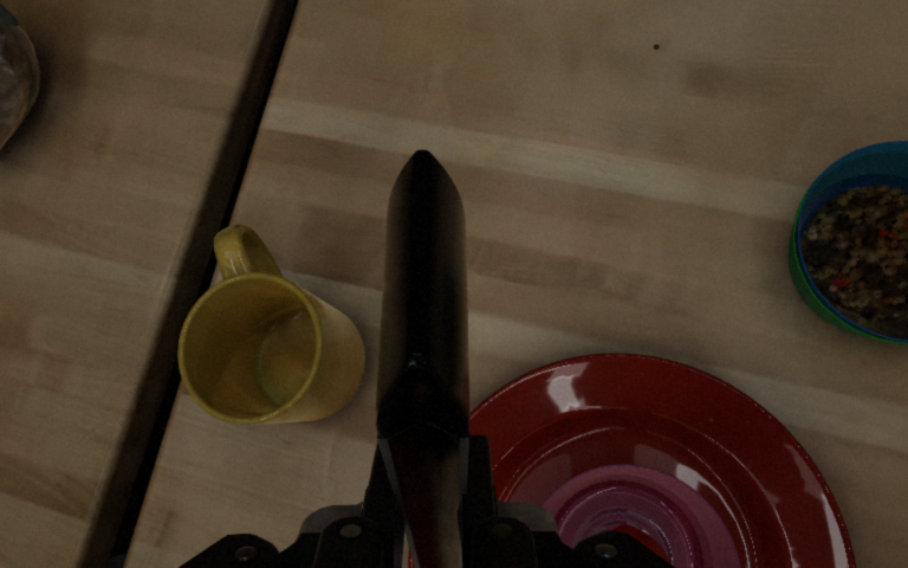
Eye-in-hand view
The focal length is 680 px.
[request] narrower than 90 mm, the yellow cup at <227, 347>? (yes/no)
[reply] No
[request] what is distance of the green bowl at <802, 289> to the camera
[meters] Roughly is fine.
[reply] Approx. 0.42 m
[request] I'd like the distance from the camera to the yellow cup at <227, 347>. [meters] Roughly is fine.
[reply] Approx. 0.44 m
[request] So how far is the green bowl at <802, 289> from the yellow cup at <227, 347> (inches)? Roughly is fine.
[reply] Approx. 14 in
